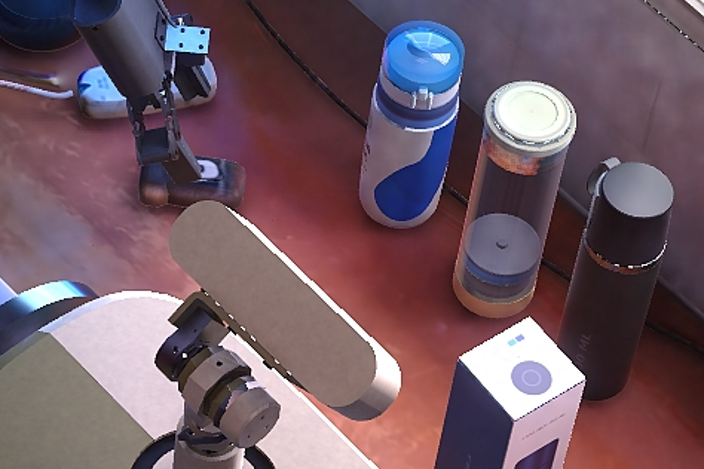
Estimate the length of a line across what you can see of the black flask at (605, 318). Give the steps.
Actual span ≈ 6.4 cm
Edges: (564, 308), (642, 328)
Span in the image = sqrt((642 - 564)^2 + (328 - 308)^2) = 81 px
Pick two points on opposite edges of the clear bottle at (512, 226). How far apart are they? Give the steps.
Actual span ≈ 6.6 cm
Edges: (466, 217), (546, 234)
Span in the image = sqrt((546 - 466)^2 + (234 - 217)^2) = 82 px
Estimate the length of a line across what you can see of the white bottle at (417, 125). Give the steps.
Actual span ≈ 7.2 cm
Edges: (368, 116), (454, 132)
Span in the image = sqrt((454 - 368)^2 + (132 - 116)^2) = 87 px
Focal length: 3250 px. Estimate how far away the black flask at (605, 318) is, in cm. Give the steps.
Depth = focal length * actual span / span in the image = 3250 * 6.4 / 81 = 256.8 cm
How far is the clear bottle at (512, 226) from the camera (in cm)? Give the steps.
Depth = focal length * actual span / span in the image = 3250 * 6.6 / 82 = 261.6 cm
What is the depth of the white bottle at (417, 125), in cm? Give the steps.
Depth = focal length * actual span / span in the image = 3250 * 7.2 / 87 = 269.0 cm
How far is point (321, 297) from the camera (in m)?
1.779
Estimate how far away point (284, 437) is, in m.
1.923
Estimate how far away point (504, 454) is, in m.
2.373
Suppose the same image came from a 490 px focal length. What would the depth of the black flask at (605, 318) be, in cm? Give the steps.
Depth = focal length * actual span / span in the image = 490 * 6.4 / 81 = 38.7 cm
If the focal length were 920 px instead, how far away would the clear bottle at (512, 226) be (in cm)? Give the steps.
Depth = focal length * actual span / span in the image = 920 * 6.6 / 82 = 74.0 cm
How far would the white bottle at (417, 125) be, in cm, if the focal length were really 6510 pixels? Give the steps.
Depth = focal length * actual span / span in the image = 6510 * 7.2 / 87 = 538.8 cm
